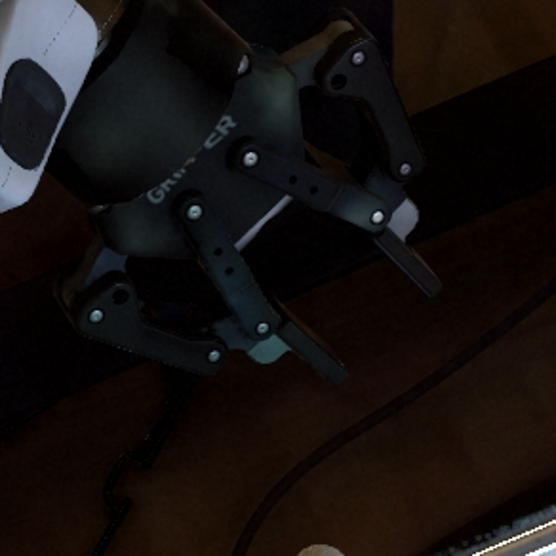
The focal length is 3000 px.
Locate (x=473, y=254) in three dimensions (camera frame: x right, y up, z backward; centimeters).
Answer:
(12.7, 1.6, -195.5)

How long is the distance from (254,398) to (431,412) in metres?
0.11

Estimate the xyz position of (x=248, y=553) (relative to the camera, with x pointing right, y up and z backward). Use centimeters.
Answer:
(-1.8, -17.2, -187.3)

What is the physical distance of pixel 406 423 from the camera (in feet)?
6.25

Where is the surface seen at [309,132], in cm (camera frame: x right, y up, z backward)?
(1.8, 8.2, -169.0)

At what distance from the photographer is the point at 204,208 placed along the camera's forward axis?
978mm

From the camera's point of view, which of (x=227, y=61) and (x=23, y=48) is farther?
(x=227, y=61)

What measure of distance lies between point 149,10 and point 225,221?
94mm

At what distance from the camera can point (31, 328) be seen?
1826 mm

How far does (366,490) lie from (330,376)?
2.816 ft

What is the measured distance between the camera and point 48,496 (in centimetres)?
189.2

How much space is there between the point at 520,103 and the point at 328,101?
0.25 meters

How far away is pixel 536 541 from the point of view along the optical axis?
0.95 m

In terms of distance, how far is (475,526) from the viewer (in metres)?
1.87

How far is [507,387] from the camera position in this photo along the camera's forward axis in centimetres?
191.5

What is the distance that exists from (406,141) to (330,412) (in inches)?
36.29

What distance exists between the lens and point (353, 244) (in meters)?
1.84

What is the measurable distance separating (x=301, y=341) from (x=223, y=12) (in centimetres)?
53.8

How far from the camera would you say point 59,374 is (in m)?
1.81
